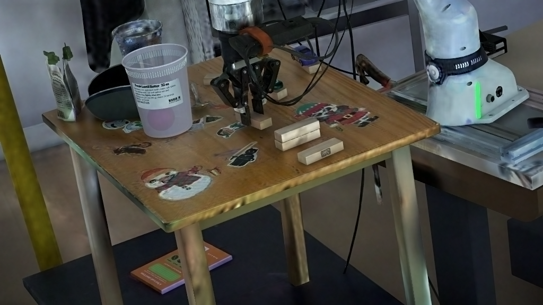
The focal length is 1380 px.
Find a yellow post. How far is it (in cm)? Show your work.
Pixel: (16, 138)
Edge pixels: (7, 167), (31, 159)
Size in the image = √((31 - 7)² + (167 - 159)²) = 25 px
Physical size ≈ 6.2 cm
Distance = focal length × physical size / size in the image = 1380 × 6.2 / 25 = 342.2 cm
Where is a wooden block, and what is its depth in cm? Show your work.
Pixel: (325, 149)
Edge pixels: (298, 160), (342, 141)
Size in the image = √((342 - 298)² + (160 - 141)²) = 48 px
Physical size ≈ 8.0 cm
Distance = focal length × physical size / size in the image = 1380 × 8.0 / 48 = 230.0 cm
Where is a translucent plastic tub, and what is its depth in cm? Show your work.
Pixel: (154, 69)
Edge pixels: (153, 45), (160, 137)
Size in the image = √((160 - 153)² + (137 - 45)²) = 92 px
Physical size ≈ 17.0 cm
Distance = focal length × physical size / size in the image = 1380 × 17.0 / 92 = 255.0 cm
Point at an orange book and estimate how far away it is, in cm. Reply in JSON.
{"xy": [172, 273], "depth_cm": 307.6}
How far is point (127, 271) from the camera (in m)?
3.13
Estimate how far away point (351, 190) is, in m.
4.26
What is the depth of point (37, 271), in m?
4.08
